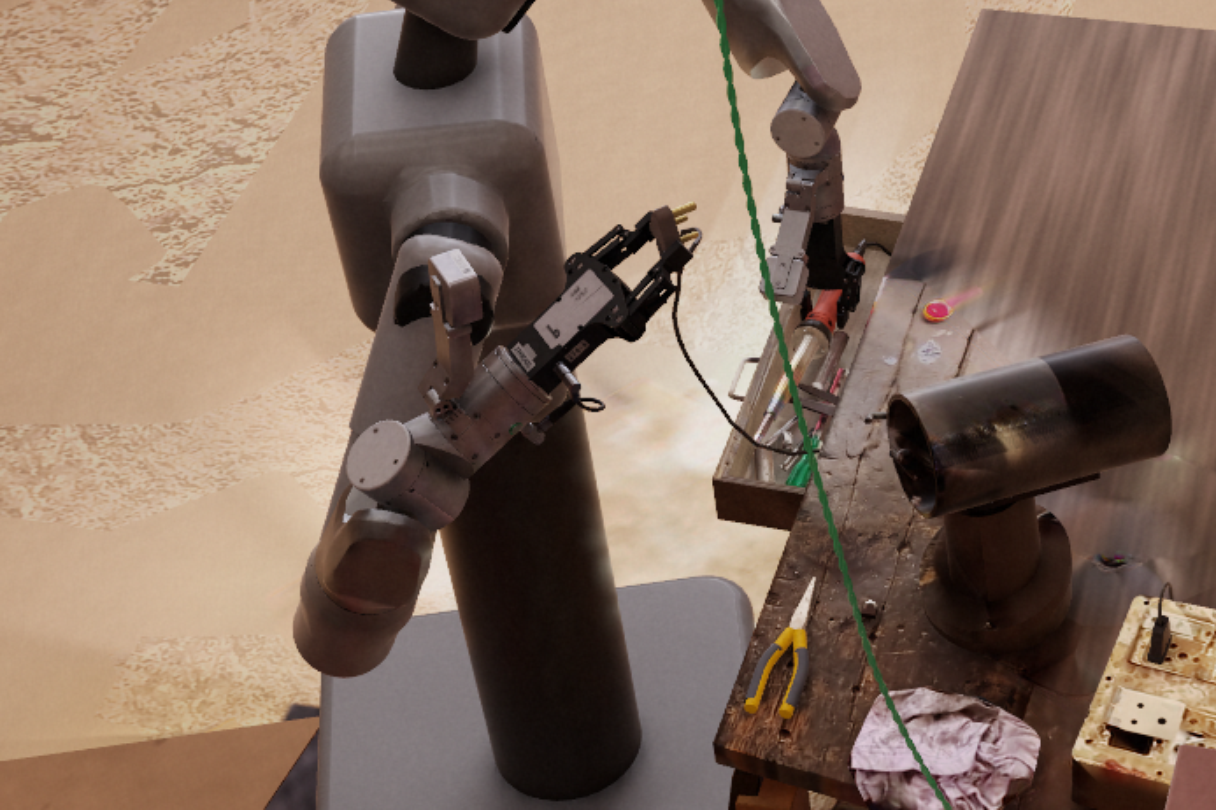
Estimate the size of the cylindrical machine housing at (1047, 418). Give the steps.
Actual span ≈ 25.0 cm
Edge pixels: (893, 461), (1164, 387)
Span in pixels = √((1164 − 893)² + (461 − 387)²) = 281 px
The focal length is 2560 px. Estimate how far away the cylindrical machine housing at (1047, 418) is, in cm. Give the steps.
Distance from the camera = focal length × actual span / span in pixels = 2560 × 25.0 / 281 = 227.8 cm
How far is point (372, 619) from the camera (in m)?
2.069
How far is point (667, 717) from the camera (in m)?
2.953
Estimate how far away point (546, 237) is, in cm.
230.7
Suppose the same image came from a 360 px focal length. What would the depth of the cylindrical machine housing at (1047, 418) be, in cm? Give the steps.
Distance from the camera = focal length × actual span / span in pixels = 360 × 25.0 / 281 = 32.0 cm
